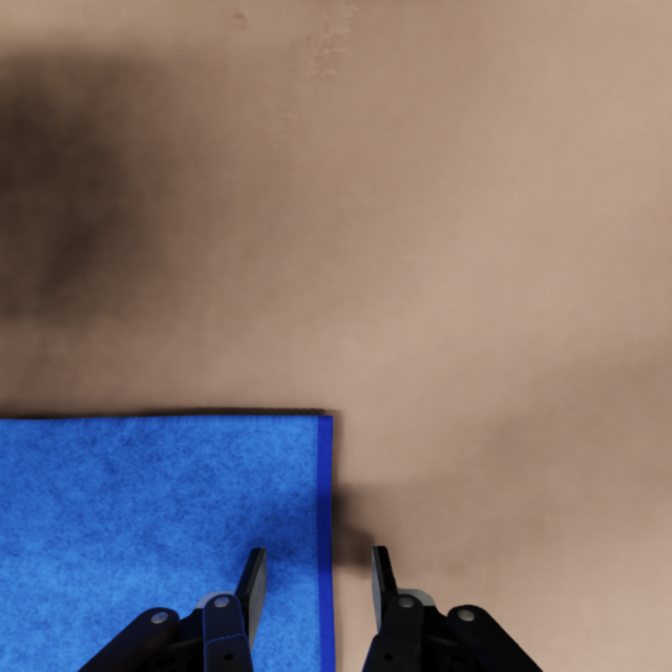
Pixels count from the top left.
Prompt: Find the real distance, not the image one, between the surface at [335, 528] and the surface at [261, 172]. In m, please. Digits only.
Response: 0.161

Prompt: From the camera, how far is the surface at [108, 303]? In m, please. Digits only.
Response: 0.189

Prompt: Give me the range from the camera to the surface at [335, 528]. In m, please. Digits only.
Response: 0.192

Prompt: Please report the distance between the lens and the surface at [46, 252]. In m, please. Digits only.
Response: 0.189

